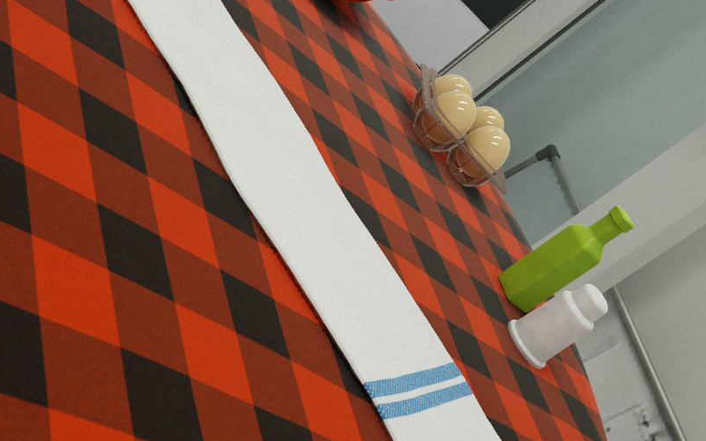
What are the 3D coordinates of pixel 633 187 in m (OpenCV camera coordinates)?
(0.497, -0.059, 1.886)

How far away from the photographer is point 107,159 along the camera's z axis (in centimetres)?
51.2

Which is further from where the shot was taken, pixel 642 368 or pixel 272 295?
pixel 642 368

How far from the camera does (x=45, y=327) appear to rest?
1.317ft

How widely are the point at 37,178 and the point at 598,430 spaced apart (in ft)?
1.851

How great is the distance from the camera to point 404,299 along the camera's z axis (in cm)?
69.3

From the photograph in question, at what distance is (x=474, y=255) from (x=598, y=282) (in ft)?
3.262

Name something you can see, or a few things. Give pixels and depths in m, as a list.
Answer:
- white container (538, 341): 0.828 m
- egg (454, 103): 0.958 m
- green bottle (586, 247): 0.860 m

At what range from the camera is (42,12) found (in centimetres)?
55.0

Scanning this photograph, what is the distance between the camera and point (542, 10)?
8.058ft

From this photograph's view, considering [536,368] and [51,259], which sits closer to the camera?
[51,259]

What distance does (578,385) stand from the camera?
90.2 cm

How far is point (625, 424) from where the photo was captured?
70.89 inches

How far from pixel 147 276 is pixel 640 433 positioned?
145.2cm

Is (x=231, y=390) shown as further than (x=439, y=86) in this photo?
No

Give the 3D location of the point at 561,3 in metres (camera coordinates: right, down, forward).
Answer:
(0.474, -0.495, 2.416)

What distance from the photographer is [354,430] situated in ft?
1.786

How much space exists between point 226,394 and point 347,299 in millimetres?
163
